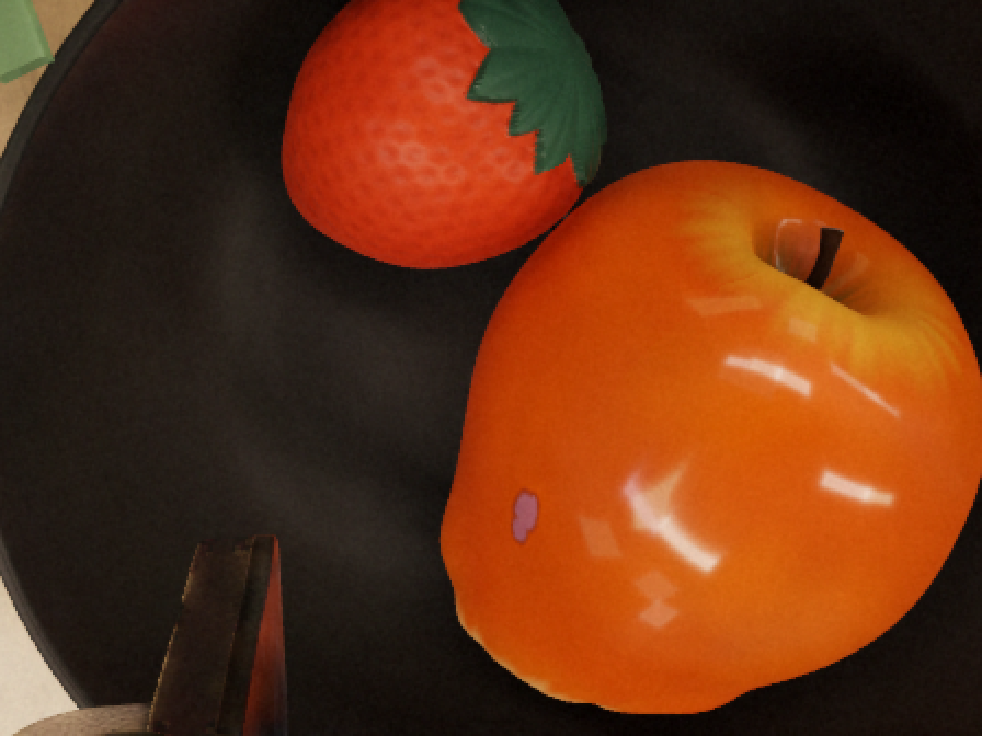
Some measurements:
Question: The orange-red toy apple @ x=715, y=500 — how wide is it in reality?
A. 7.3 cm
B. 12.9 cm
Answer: A

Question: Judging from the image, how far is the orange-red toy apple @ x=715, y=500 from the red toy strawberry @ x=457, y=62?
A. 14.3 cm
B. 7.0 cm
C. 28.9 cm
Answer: B

